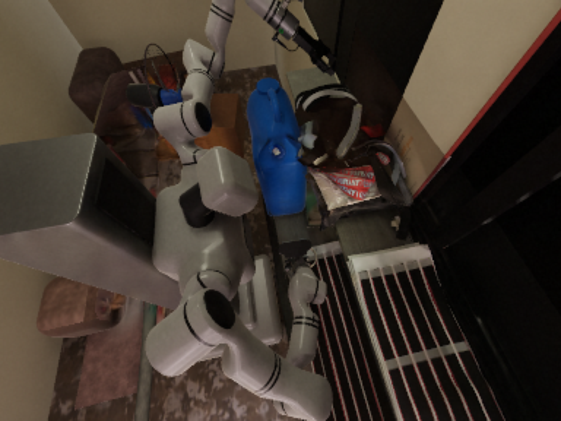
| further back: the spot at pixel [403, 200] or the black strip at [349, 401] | black strip at [349, 401] |
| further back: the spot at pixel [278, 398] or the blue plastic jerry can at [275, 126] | blue plastic jerry can at [275, 126] |
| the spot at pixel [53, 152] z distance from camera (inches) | 15.8 |
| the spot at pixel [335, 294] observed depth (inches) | 35.6 |
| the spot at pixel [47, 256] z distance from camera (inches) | 15.9 |
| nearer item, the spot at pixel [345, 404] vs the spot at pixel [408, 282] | spot at pixel [408, 282] |
